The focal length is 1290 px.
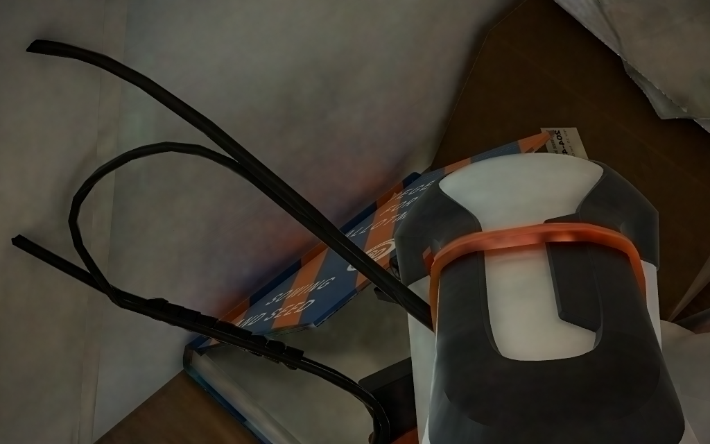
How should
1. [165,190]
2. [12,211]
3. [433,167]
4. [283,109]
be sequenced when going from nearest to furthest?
[12,211] → [165,190] → [283,109] → [433,167]

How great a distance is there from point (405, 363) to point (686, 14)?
431mm

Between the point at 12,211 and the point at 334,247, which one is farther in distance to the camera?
the point at 12,211

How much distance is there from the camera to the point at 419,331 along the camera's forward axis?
0.481 metres

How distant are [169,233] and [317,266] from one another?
0.541 ft

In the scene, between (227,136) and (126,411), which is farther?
(126,411)

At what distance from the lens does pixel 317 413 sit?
0.837 m

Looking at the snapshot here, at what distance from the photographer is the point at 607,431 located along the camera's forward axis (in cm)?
29.2

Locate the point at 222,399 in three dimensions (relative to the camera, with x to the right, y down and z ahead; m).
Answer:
(-0.088, 0.118, 0.861)

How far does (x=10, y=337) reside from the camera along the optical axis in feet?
2.000

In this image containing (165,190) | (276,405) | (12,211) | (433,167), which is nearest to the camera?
(12,211)

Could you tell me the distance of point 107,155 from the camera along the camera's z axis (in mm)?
582

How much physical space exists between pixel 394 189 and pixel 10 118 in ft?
1.631

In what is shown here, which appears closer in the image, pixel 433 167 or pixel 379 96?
pixel 379 96

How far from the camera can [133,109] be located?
0.609 metres

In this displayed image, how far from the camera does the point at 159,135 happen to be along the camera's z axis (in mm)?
645

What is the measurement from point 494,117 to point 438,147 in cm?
7.7

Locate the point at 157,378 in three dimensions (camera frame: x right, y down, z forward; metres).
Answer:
(-0.130, 0.103, 0.851)

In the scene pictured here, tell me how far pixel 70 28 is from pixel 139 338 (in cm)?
33.3

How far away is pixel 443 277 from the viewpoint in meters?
0.398

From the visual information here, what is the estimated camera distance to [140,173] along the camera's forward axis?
2.144ft

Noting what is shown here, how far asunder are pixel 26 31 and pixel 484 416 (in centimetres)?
25.0

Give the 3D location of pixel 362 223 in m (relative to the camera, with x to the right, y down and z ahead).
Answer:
(0.006, 0.001, 0.925)
